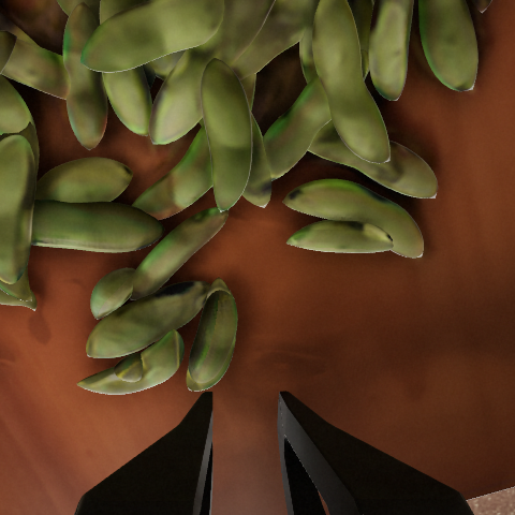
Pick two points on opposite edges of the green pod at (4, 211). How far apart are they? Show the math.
Actual size ≈ 4.2 cm
Opposite edges: (1, 289), (9, 133)
Size in pixels = √((9 − 1)² + (289 − 133)²) = 156 px
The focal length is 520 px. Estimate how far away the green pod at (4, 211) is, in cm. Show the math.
Distance = focal length × actual size ÷ size in pixels = 520 × 4.2 ÷ 156 = 14.0 cm
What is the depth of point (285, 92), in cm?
13.4
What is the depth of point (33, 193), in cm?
13.3
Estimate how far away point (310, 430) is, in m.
0.12
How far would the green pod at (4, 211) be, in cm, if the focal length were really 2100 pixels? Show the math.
Distance = focal length × actual size ÷ size in pixels = 2100 × 4.2 ÷ 156 = 56.5 cm
